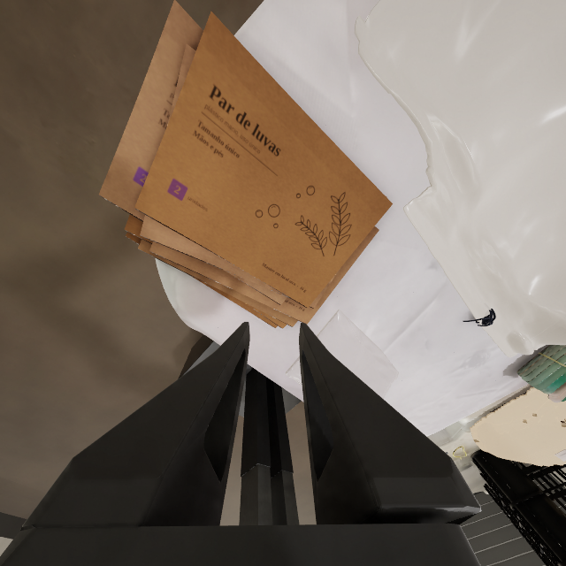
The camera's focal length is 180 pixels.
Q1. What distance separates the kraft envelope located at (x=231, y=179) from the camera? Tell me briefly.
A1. 13.8 cm from the camera.

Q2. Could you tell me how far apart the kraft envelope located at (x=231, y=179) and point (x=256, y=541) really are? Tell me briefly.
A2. Just about 16.6 cm.

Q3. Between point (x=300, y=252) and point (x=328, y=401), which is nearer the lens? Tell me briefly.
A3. Looks like point (x=328, y=401).

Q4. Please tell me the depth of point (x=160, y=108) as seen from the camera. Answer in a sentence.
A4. Its depth is about 12.0 cm.

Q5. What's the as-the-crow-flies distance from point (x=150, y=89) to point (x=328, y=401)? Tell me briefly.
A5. About 19.7 cm, straight-line.

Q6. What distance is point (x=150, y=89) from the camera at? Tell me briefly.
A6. 11.5 cm or so.

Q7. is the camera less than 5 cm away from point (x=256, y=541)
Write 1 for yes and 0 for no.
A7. 1

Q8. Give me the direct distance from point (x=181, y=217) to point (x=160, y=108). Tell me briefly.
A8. Straight line: 6.9 cm.

